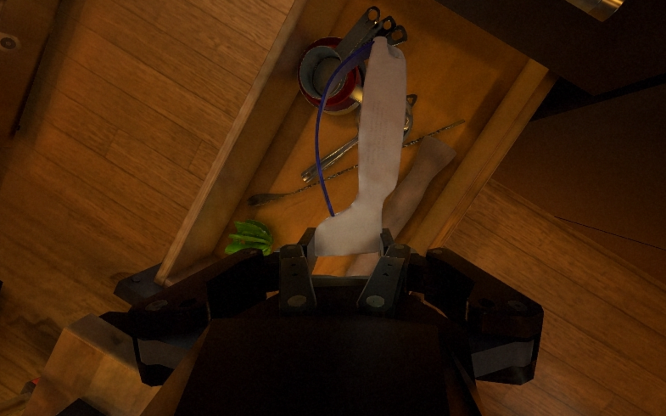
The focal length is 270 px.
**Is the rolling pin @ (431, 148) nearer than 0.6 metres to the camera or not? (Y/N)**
Y

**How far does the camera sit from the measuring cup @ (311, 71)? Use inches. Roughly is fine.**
13 inches, roughly.

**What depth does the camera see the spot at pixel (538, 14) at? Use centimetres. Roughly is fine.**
16 centimetres, roughly.

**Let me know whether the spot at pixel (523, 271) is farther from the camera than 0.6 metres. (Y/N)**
Y

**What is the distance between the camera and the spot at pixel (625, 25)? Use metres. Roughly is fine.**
Somewhere near 0.13 metres.

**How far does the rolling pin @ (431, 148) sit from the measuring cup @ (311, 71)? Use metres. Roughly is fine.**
I'd say 0.18 metres.

